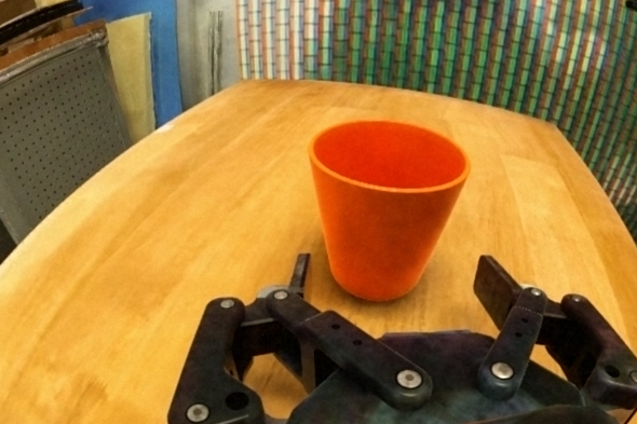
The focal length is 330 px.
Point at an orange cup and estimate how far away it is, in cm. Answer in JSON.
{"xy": [414, 169], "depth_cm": 18.5}
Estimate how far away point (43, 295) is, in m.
0.176
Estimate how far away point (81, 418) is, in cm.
12.1
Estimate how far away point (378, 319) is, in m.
0.178
